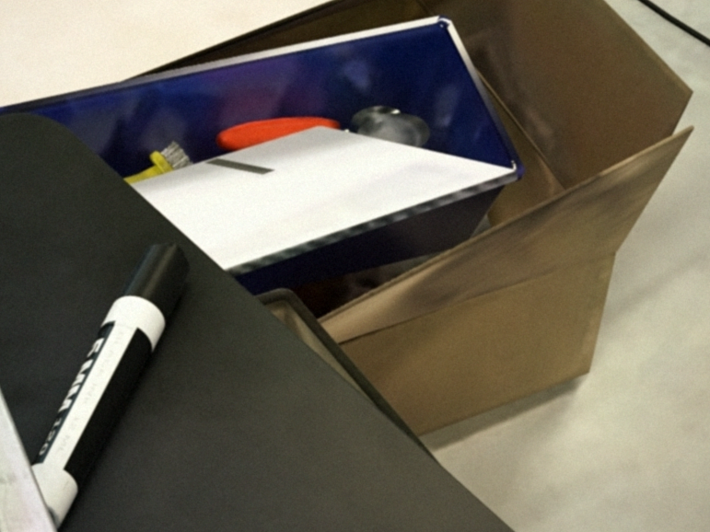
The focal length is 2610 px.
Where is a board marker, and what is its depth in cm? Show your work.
Pixel: (87, 413)
Opposite edges: (81, 369), (128, 393)
Size in the image = √((128 − 81)² + (393 − 369)²) = 53 px
True size ≈ 1.7 cm
Distance from the camera = focal length × true size ÷ size in the image = 2610 × 1.7 ÷ 53 = 83.7 cm
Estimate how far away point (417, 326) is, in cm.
171.3
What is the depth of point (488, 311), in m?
1.742
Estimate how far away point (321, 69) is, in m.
1.767
